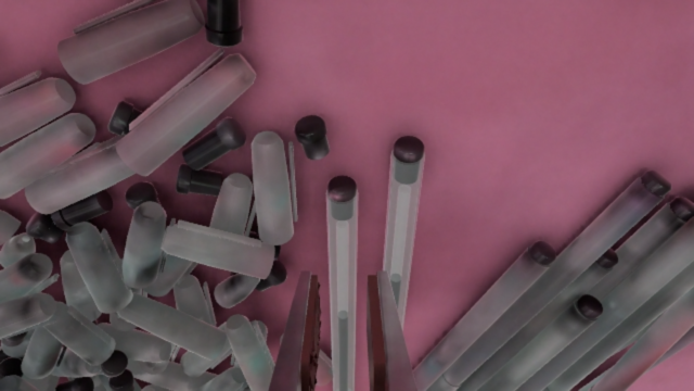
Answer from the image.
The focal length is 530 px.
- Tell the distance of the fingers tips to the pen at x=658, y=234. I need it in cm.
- ~11 cm
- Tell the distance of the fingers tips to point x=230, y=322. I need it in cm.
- ~4 cm
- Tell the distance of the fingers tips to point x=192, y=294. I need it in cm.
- ~5 cm
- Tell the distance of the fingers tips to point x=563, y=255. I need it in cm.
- ~8 cm
